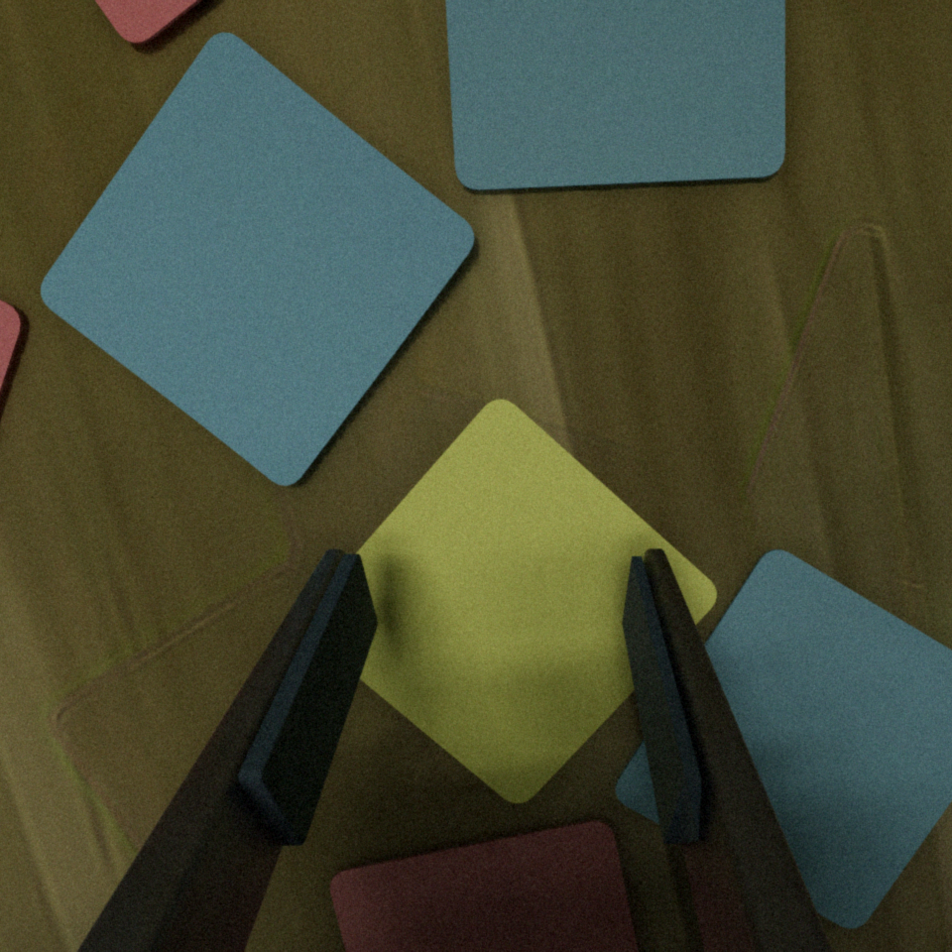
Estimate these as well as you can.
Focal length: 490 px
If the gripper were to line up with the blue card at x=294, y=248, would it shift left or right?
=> Left.
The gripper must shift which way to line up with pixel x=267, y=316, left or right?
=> Left.
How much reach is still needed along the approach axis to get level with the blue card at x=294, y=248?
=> 5.2cm.
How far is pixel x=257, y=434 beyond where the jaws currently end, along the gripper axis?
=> 3.0cm.
